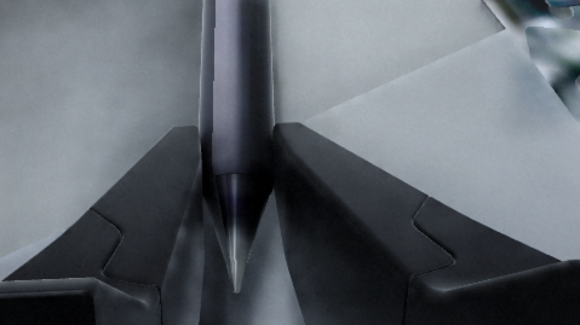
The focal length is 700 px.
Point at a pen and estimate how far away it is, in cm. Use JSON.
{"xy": [237, 6], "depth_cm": 12.3}
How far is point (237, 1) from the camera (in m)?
0.123
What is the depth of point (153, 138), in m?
0.129
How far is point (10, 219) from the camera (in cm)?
12.0
